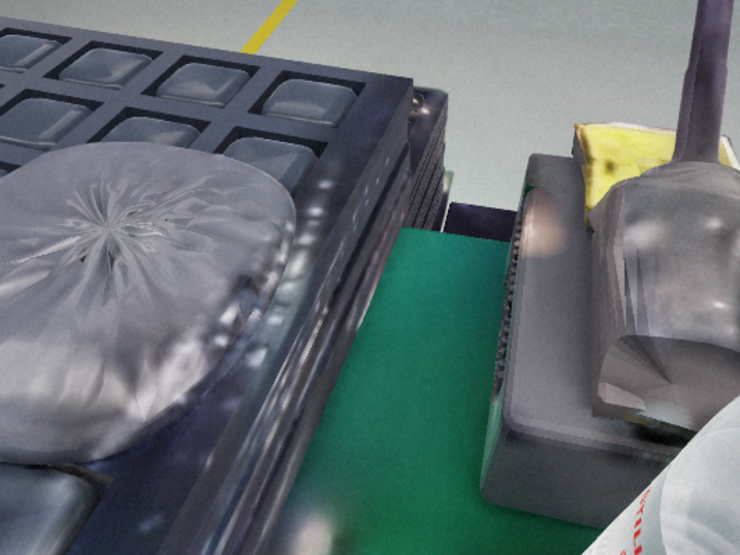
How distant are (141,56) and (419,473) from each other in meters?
0.314

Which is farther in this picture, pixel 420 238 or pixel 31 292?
pixel 420 238

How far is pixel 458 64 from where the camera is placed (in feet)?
6.388

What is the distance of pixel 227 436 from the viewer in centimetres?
19.3

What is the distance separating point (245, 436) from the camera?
208mm

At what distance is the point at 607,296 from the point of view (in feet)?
0.628

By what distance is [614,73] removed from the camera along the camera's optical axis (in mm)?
1877

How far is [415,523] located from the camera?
0.874 feet

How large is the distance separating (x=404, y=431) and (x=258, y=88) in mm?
220

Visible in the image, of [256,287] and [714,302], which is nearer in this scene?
[714,302]

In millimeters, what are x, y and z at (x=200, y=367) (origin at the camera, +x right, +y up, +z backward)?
(-60, -32, -197)

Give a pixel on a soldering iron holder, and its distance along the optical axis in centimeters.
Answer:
(671, 341), 17.1 centimeters

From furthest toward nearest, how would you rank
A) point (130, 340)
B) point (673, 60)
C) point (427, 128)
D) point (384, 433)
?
point (673, 60) → point (427, 128) → point (384, 433) → point (130, 340)

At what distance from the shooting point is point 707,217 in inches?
7.29

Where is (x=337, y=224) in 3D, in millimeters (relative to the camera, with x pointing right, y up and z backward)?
(-15, 25, -258)

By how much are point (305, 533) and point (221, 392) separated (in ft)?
0.360

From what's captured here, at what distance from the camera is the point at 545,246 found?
26.3cm

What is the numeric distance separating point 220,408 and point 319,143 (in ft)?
0.527
